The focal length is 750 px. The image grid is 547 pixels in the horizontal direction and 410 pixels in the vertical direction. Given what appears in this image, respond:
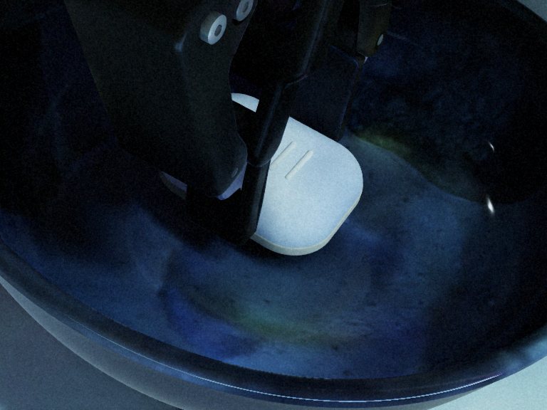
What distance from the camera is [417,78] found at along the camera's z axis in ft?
0.898

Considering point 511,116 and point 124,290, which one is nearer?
point 124,290

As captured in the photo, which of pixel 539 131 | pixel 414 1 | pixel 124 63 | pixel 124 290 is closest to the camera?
pixel 124 63

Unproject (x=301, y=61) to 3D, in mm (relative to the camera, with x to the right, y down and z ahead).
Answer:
(6, -31, 165)

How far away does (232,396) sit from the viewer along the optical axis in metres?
0.144

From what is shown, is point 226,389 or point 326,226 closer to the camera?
point 226,389

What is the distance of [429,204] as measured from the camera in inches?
9.77

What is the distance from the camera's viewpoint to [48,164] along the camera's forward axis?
0.230 m

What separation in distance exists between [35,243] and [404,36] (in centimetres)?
14.9

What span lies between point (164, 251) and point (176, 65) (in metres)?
0.110

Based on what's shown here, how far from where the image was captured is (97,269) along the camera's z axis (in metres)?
0.212

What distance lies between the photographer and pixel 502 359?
0.150 m

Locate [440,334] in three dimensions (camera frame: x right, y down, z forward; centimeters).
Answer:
(4.7, 3.6, 21.0)

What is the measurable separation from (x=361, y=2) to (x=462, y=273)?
0.283 ft

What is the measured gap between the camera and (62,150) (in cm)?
23.6

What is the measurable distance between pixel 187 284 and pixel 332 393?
8.8 cm

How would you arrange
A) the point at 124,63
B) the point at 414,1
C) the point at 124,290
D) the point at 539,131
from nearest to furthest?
the point at 124,63 → the point at 124,290 → the point at 539,131 → the point at 414,1

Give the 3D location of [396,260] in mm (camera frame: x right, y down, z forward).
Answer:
(39, 18, 235)

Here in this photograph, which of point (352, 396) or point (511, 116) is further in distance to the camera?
point (511, 116)

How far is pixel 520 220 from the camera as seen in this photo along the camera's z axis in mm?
233

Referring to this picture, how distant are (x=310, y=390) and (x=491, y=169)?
0.136 m

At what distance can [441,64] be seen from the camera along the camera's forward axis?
268 mm

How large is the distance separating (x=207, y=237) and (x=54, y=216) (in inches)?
1.84
